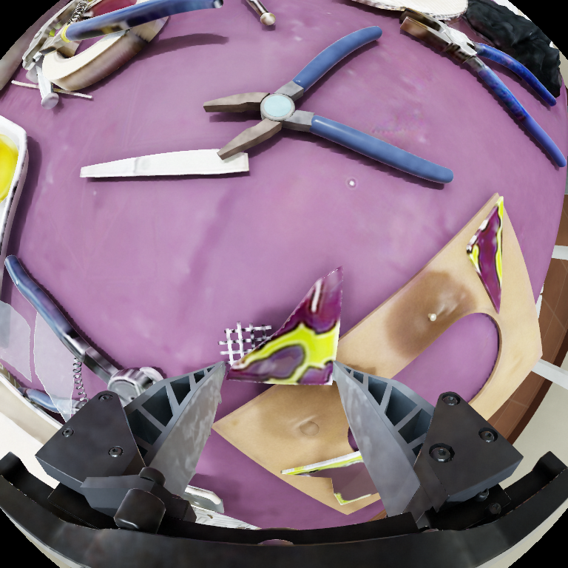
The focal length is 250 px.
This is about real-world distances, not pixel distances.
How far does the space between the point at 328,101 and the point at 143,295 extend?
0.487 feet

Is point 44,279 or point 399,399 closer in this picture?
point 399,399

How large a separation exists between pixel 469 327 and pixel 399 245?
0.264 ft

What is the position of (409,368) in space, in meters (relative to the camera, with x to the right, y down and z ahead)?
(0.078, 0.053, 0.136)

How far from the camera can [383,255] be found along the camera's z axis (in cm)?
12.4

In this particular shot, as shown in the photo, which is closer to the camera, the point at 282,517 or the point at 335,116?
the point at 335,116

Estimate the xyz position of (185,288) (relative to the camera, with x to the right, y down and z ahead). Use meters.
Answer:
(-0.052, 0.002, 0.124)

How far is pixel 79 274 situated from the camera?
121 millimetres

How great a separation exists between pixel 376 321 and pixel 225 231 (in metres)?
0.090

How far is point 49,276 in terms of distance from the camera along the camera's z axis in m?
0.120

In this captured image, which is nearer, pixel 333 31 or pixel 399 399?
pixel 399 399

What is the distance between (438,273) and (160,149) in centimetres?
16.9

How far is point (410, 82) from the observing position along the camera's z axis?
0.349 ft

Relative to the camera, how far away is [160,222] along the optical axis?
0.388 ft

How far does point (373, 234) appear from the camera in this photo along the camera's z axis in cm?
12.2

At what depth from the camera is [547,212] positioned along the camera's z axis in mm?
121

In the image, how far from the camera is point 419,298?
12.3 centimetres
